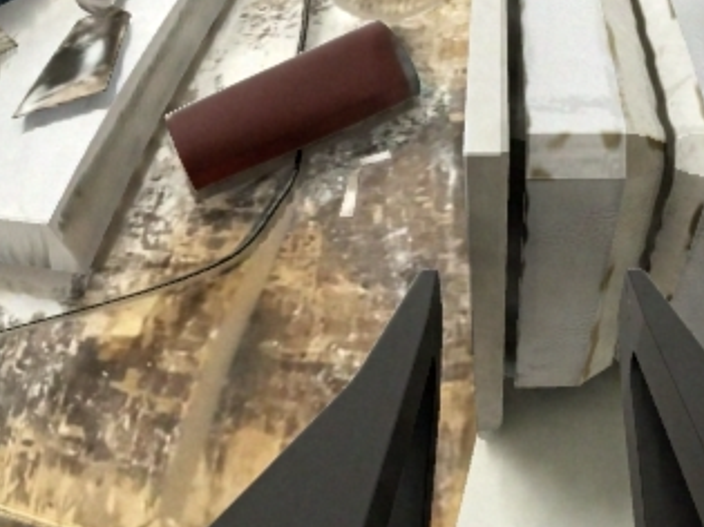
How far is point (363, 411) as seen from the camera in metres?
0.084

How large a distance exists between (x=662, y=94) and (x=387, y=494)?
107mm

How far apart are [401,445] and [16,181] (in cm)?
23.9

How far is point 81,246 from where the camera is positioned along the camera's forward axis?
0.888ft

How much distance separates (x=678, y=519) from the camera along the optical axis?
0.097 metres

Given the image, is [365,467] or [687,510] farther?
[687,510]

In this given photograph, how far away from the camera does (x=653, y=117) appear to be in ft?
0.420

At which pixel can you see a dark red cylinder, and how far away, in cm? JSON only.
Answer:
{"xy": [242, 112], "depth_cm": 27.1}

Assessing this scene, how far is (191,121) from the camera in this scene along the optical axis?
27.3 cm

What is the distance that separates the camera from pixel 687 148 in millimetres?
124

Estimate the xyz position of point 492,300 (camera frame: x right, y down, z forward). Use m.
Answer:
(0.030, 0.008, 0.146)

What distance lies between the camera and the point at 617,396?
20.1 centimetres

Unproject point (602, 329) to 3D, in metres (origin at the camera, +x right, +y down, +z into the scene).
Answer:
(0.065, 0.019, 0.169)

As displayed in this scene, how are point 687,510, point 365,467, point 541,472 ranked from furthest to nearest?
point 541,472
point 687,510
point 365,467

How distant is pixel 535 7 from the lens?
0.145m

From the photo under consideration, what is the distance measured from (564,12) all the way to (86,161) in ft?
0.670

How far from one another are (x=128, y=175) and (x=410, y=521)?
0.236 metres
